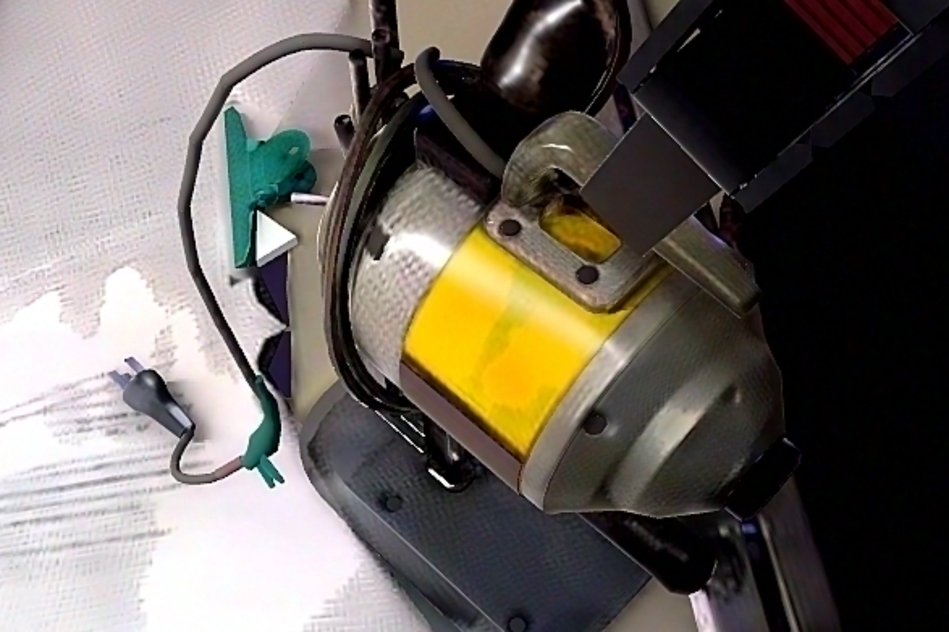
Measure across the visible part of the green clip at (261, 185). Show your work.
Actual span ≈ 6.0 cm
Opposite edges: (229, 188), (315, 181)
Apparent span = √((315 - 229)² + (188 - 181)²) = 86 px
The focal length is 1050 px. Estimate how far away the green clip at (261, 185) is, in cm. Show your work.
Distance = focal length × actual span / apparent span = 1050 × 6.0 / 86 = 73.3 cm
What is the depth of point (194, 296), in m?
0.701
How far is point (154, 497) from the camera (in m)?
0.636
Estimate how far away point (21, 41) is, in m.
0.827
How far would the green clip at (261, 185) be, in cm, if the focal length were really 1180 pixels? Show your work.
Distance = focal length × actual span / apparent span = 1180 × 6.0 / 86 = 82.3 cm
